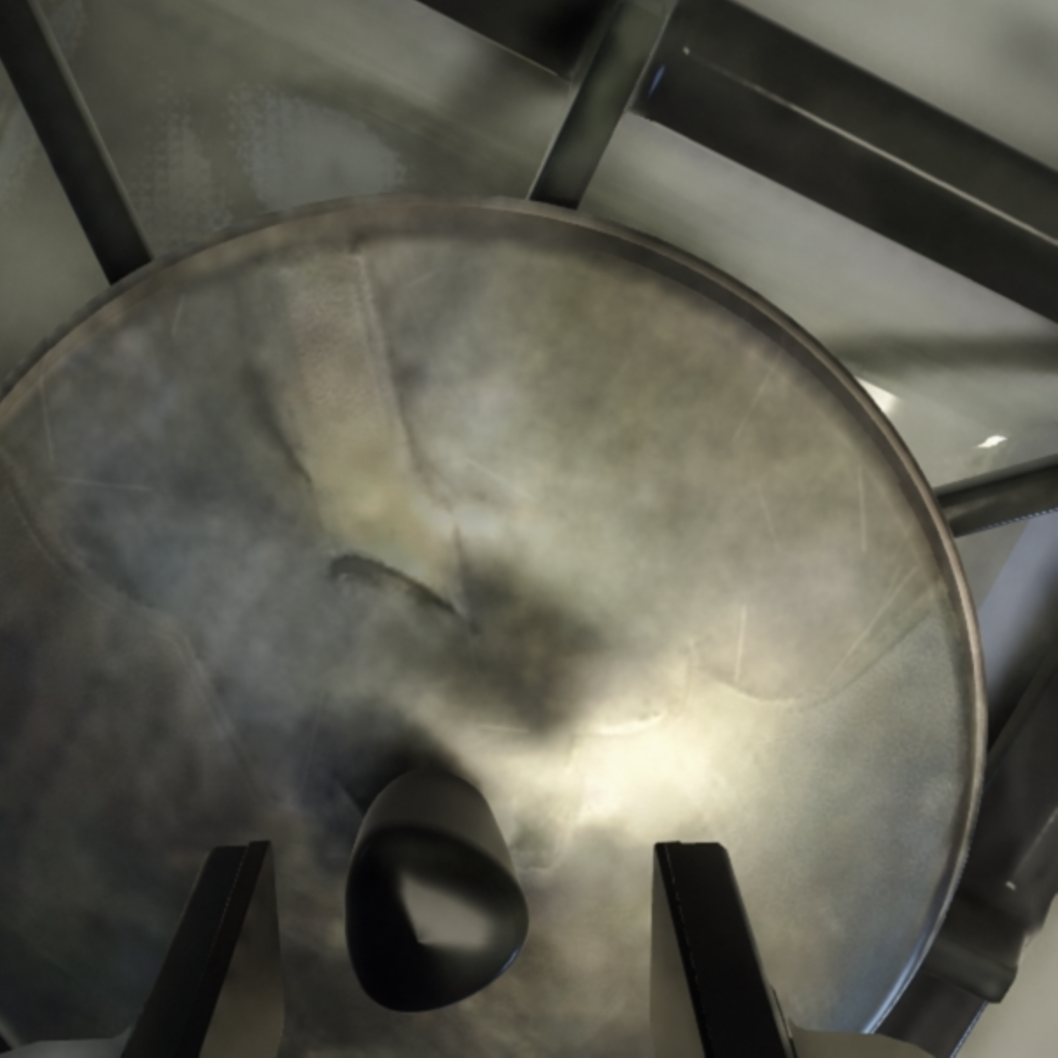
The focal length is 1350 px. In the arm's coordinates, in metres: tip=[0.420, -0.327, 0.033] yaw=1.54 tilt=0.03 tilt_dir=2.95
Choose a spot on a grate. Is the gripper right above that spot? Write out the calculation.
Grate: at (992, 240)
Going straight down, the gripper lands at: (473, 748)
Offset right in the picture ≈ 0.080 m
Offset up in the picture ≈ 0.062 m
Picture right, in the arm's axes = (cos(yaw), sin(yaw)) = (cos(1.54), sin(1.54)) = (0.031, 1.000)
Picture up, in the arm's axes = (-sin(yaw), cos(yaw)) = (-1.000, 0.031)
Move = offset right × picture right + offset up × picture up = 0.080 × (0.031, 1.000) + 0.062 × (-1.000, 0.031) = (-0.060, 0.082) m
Goal = tip + move = (0.420, -0.327) + (-0.060, 0.082) = (0.360, -0.245) m
Length of the move = √((-0.060)² + 0.082²) = 0.102 m
Lined up (within 0.02 m)? 0.102 ≥ 0.02, so no
